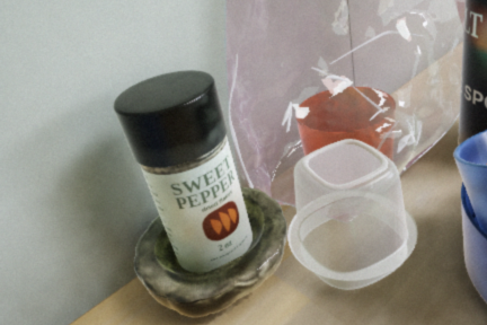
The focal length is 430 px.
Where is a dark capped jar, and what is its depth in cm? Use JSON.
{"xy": [213, 237], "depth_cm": 22.8}
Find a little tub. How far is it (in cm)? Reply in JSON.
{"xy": [345, 247], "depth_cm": 22.2}
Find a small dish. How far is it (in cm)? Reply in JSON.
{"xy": [265, 248], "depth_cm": 23.6}
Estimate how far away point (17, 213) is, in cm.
22.0
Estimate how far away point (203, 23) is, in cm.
27.4
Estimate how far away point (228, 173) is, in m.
0.22
